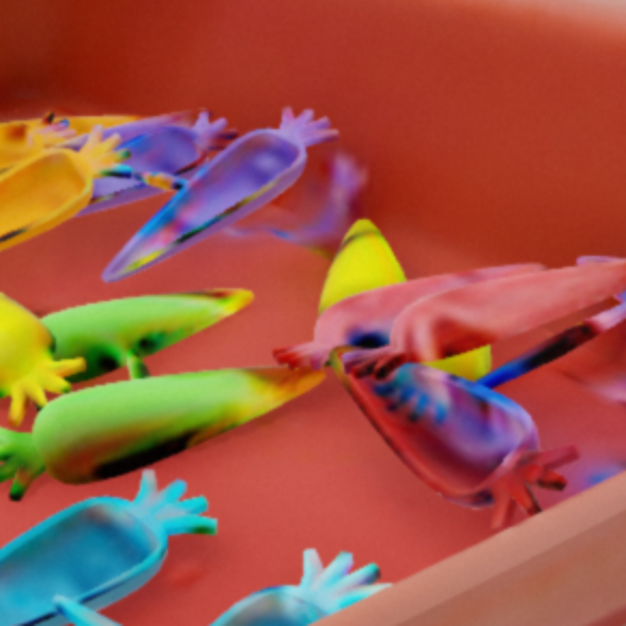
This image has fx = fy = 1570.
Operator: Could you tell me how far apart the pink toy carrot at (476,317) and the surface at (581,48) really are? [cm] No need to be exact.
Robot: about 5cm
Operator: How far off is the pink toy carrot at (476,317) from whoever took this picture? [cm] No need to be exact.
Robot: about 18cm
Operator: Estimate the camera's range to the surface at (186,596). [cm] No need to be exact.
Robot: about 17cm
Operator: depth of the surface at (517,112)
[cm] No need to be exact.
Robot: about 22cm
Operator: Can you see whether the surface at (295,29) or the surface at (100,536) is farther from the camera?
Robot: the surface at (295,29)
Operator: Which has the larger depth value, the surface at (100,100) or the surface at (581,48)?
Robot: the surface at (100,100)
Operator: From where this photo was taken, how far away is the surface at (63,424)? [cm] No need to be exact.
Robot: about 19cm
